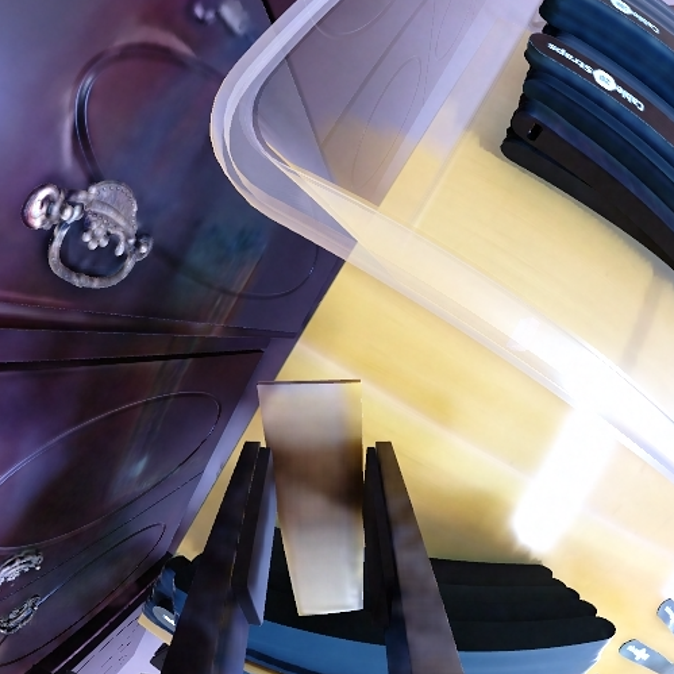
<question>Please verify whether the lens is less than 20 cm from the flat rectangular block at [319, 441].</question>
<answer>Yes</answer>
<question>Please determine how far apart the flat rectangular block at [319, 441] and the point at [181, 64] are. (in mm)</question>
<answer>Around 186 mm</answer>
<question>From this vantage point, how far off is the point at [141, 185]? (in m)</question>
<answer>Around 0.163 m</answer>
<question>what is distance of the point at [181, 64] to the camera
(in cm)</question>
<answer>Around 13.5 cm</answer>
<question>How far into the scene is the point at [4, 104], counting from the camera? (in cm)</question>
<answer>Around 6.9 cm</answer>
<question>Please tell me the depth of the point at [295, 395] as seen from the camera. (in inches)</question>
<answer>Around 3.7 in</answer>
